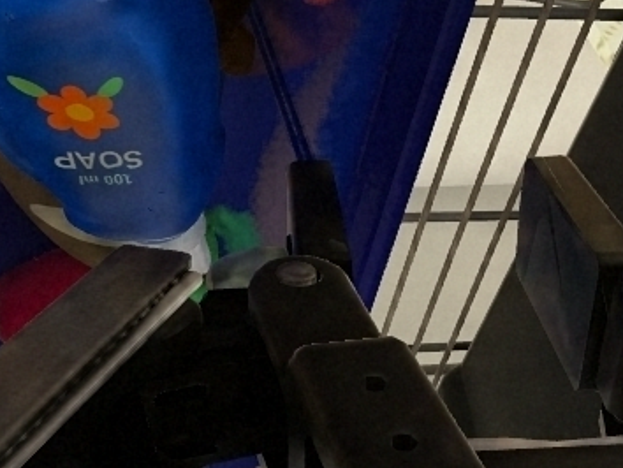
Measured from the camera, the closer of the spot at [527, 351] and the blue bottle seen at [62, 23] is the blue bottle seen at [62, 23].
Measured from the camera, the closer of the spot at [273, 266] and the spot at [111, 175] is the spot at [273, 266].
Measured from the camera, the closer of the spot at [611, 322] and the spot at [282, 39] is the spot at [611, 322].
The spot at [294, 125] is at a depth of 28 centimeters.
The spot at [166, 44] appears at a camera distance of 25 centimeters.
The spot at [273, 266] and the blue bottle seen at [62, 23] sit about 14 centimeters from each other.
